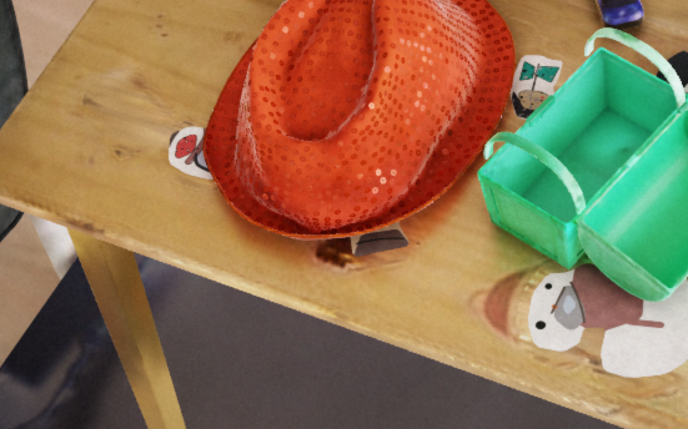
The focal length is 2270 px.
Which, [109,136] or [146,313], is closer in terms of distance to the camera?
[109,136]

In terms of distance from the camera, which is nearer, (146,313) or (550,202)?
(550,202)

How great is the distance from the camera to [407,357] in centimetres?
213.3

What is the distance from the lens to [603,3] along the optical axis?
1653 mm

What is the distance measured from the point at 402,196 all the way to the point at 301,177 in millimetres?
79

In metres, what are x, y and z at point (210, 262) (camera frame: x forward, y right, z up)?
(1.581, -0.093, -0.034)

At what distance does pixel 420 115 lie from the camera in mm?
1567

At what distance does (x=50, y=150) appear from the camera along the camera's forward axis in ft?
5.451

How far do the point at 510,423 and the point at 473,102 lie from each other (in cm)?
52.6

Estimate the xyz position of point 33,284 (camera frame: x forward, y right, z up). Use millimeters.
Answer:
(2778, -381, -86)

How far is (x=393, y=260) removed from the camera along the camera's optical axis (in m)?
1.563

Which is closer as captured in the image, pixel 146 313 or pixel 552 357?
pixel 552 357

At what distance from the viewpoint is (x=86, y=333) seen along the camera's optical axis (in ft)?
7.209

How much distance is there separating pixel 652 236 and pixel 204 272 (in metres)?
0.311

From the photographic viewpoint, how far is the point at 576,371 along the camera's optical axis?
58.66 inches

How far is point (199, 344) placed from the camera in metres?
2.172

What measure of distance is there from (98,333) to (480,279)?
73.5cm

